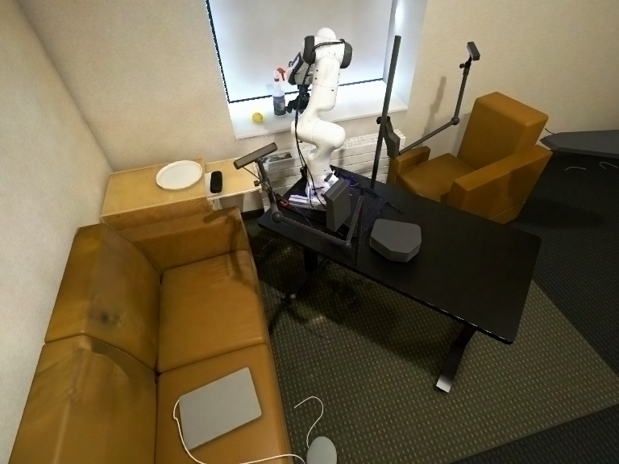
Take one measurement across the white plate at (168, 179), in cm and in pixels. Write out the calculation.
Physical span ≈ 26.3 cm
Edge pixels: (156, 181), (202, 169)
Span in pixels = √((202 − 156)² + (181 − 169)²) = 48 px
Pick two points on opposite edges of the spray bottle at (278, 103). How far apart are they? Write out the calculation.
Physical span ≈ 22.1 cm
Edge pixels: (276, 82), (280, 116)
Span in pixels = √((280 − 276)² + (116 − 82)²) = 34 px
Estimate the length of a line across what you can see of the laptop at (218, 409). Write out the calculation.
Physical span ≈ 21.3 cm
Edge pixels: (207, 384), (228, 432)
Span in pixels = √((228 − 207)² + (432 − 384)²) = 52 px
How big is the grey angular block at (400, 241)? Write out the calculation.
Physical span ≈ 20.6 cm
Edge pixels: (370, 236), (419, 245)
Span in pixels = √((419 − 370)² + (245 − 236)²) = 50 px
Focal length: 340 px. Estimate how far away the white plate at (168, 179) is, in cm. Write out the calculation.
Distance = focal length × physical span ÷ span in pixels = 340 × 26.3 ÷ 48 = 186.3 cm
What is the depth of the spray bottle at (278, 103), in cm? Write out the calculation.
Distance = focal length × physical span ÷ span in pixels = 340 × 22.1 ÷ 34 = 221.0 cm
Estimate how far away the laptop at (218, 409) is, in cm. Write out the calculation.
Distance = focal length × physical span ÷ span in pixels = 340 × 21.3 ÷ 52 = 139.3 cm
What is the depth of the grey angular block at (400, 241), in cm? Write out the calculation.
Distance = focal length × physical span ÷ span in pixels = 340 × 20.6 ÷ 50 = 140.1 cm
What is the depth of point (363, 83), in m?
2.62
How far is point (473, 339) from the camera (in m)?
1.99
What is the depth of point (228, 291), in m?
1.74
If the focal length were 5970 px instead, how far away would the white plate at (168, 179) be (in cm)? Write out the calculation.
Distance = focal length × physical span ÷ span in pixels = 5970 × 26.3 ÷ 48 = 3271.1 cm
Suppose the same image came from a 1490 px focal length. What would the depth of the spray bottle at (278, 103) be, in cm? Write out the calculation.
Distance = focal length × physical span ÷ span in pixels = 1490 × 22.1 ÷ 34 = 968.5 cm
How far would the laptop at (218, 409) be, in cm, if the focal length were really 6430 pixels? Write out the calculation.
Distance = focal length × physical span ÷ span in pixels = 6430 × 21.3 ÷ 52 = 2633.8 cm
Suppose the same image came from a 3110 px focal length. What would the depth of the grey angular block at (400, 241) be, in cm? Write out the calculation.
Distance = focal length × physical span ÷ span in pixels = 3110 × 20.6 ÷ 50 = 1281.3 cm
